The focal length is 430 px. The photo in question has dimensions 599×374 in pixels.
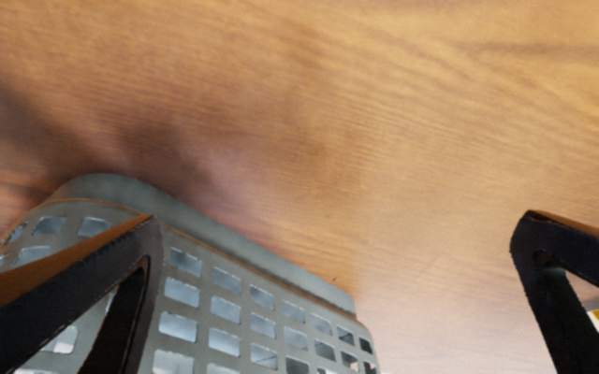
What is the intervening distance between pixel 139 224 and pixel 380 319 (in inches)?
17.82

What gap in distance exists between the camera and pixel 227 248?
344 millimetres

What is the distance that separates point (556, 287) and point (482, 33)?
0.153 m

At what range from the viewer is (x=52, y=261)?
0.259 feet

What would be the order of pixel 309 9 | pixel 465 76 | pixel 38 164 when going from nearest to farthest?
pixel 309 9 → pixel 465 76 → pixel 38 164

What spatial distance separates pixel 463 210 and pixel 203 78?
22.0 centimetres

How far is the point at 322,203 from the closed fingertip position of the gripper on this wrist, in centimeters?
21.0

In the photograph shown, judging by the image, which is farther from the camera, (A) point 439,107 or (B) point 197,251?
(B) point 197,251

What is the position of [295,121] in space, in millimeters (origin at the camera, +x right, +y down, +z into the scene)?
(-3, -40, 263)

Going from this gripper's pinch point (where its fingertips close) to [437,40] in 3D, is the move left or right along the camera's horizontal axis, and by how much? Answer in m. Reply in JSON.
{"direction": "right", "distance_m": 0.059}

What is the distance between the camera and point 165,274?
27.0 cm

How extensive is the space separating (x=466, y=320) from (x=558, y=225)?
461mm

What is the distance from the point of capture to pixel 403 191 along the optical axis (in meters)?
0.317

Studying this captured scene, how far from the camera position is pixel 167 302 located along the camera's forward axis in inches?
10.24

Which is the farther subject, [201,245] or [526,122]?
[201,245]

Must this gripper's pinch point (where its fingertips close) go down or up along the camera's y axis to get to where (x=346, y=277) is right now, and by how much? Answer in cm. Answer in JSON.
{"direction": "down", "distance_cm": 7.7}

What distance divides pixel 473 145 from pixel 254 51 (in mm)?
152

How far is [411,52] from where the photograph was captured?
225mm

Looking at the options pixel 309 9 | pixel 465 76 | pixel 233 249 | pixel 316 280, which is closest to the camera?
pixel 309 9

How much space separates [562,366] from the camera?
0.327 feet

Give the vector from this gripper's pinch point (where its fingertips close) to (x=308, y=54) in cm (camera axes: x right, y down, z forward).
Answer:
(-0.6, -8.1, 10.7)

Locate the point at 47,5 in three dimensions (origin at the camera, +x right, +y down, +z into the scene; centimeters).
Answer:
(-11.9, -8.6, 20.4)

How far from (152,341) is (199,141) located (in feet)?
0.399

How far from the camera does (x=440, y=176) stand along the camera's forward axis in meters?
0.304

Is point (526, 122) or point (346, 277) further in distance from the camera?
point (346, 277)

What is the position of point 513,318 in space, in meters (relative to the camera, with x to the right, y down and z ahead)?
(0.251, 0.155, 0.510)

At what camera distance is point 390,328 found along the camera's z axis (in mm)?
535
